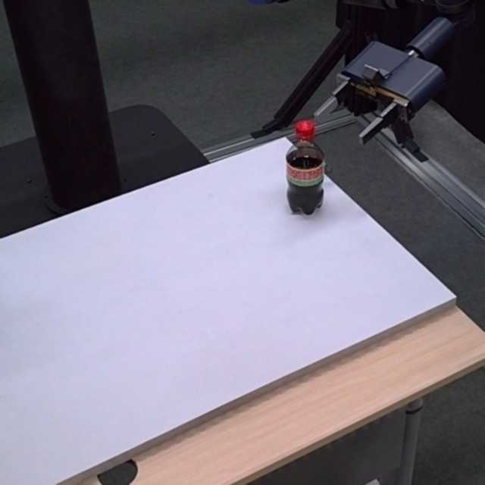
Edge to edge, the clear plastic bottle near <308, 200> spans 0.06 meters.
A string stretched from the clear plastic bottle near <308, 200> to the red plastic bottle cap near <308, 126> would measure 0.13 meters.
